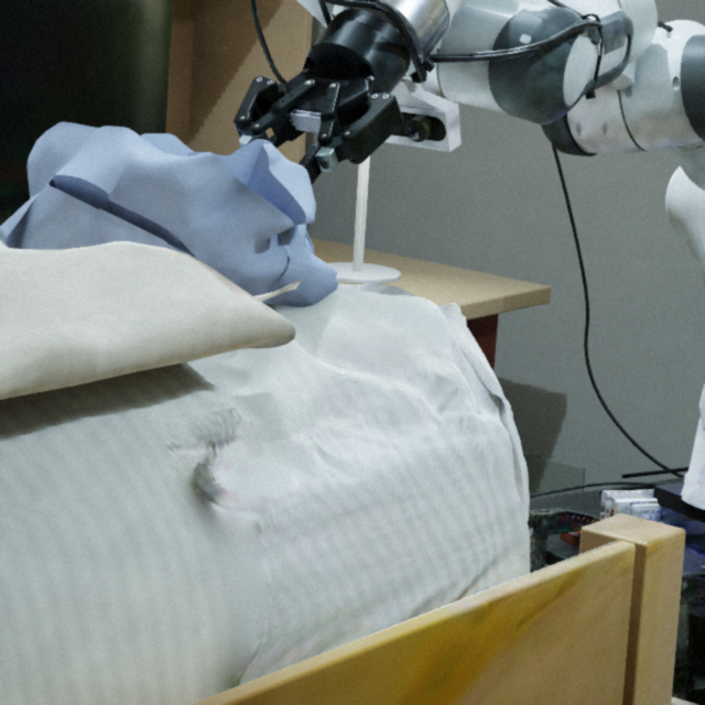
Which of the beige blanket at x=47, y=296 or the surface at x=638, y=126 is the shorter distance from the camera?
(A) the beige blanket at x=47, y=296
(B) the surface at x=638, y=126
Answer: (A) the beige blanket at x=47, y=296
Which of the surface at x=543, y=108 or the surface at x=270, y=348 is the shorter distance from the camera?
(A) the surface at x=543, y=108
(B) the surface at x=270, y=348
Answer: (B) the surface at x=270, y=348
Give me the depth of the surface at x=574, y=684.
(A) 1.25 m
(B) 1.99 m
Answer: (B) 1.99 m
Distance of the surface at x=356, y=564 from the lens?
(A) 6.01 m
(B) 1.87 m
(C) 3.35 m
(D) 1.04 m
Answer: (B) 1.87 m
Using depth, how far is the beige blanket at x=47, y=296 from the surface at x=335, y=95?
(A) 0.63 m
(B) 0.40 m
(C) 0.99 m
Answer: (B) 0.40 m
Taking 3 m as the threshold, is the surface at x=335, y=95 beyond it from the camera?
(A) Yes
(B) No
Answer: (B) No
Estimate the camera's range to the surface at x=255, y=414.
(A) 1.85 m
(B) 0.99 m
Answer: (A) 1.85 m
